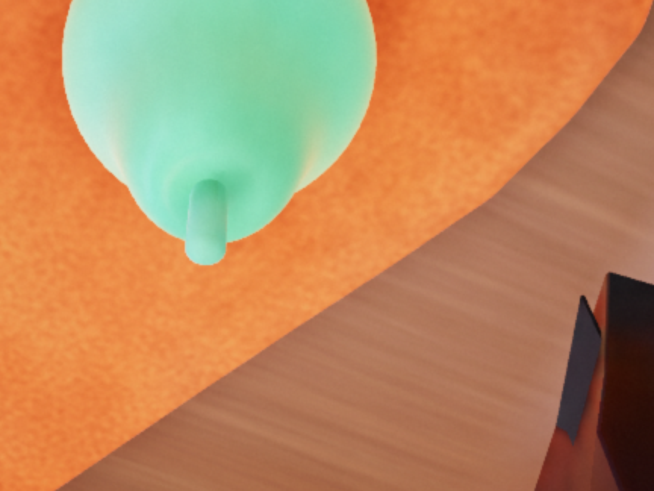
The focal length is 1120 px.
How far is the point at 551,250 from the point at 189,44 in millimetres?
88

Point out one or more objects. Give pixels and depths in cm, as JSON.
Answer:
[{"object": "green pear", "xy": [167, 29], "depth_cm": 12.6}]

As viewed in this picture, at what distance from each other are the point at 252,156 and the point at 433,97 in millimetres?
59

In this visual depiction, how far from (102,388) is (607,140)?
0.317 feet

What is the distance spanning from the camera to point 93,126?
13.8cm

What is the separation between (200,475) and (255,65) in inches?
4.50

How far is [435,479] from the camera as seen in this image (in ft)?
0.720

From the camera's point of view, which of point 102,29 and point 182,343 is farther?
point 182,343

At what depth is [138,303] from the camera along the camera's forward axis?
19.0 cm

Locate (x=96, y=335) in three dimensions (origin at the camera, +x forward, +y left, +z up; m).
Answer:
(0.193, 0.040, -0.016)

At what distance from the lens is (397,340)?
19.9cm

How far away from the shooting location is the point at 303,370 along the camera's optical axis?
0.202 meters

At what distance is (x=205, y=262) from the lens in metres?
0.112

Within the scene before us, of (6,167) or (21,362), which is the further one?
(21,362)

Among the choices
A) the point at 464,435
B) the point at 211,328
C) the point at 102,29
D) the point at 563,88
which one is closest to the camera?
the point at 102,29

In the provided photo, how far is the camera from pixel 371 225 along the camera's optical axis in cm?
18.3

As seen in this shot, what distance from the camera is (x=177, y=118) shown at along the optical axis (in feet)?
0.386

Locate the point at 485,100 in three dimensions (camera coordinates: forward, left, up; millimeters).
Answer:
(171, -24, 22)
